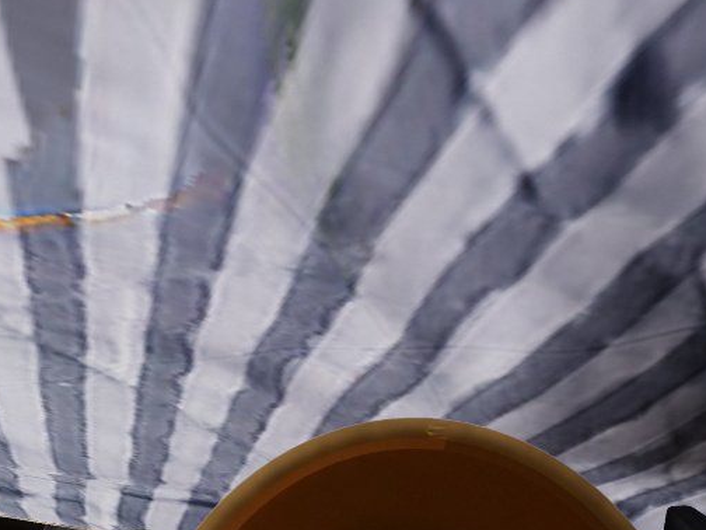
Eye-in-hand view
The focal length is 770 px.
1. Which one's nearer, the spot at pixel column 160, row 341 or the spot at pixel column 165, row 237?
The spot at pixel column 165, row 237
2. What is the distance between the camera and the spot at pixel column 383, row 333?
Around 13.9 cm
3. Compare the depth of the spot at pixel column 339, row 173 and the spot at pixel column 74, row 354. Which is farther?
The spot at pixel column 74, row 354
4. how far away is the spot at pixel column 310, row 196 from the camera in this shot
Around 10.5 cm
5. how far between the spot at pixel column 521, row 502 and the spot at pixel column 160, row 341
Around 7.9 cm
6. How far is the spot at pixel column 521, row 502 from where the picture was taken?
Around 11.5 cm
